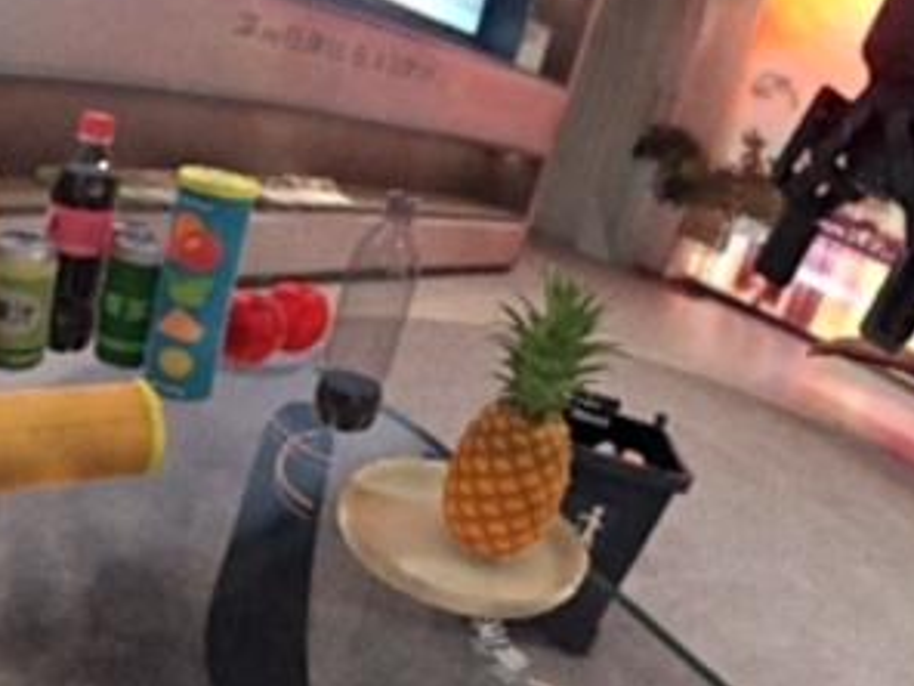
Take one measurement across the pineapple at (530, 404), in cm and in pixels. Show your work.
Physical size ≈ 20.3 cm
Edge pixels: (460, 543), (586, 296)
Size in pixels = √((586 - 460)² + (543 - 296)²) = 277 px
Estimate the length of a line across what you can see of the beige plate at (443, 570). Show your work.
Physical size ≈ 19.5 cm
Edge pixels: (342, 489), (570, 594)
Size in pixels = √((570 - 342)² + (594 - 489)²) = 251 px
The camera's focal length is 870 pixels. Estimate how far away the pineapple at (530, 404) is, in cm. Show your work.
Depth = focal length × physical size / size in pixels = 870 × 20.3 / 277 = 63.8 cm
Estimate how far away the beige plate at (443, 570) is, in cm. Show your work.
Depth = focal length × physical size / size in pixels = 870 × 19.5 / 251 = 67.6 cm
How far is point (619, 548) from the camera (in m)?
1.18
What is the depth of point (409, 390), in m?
2.08
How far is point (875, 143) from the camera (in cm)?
32.8
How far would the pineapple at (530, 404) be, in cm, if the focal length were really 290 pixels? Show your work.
Depth = focal length × physical size / size in pixels = 290 × 20.3 / 277 = 21.3 cm
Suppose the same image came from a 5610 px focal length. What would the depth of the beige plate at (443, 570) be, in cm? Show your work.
Depth = focal length × physical size / size in pixels = 5610 × 19.5 / 251 = 435.8 cm
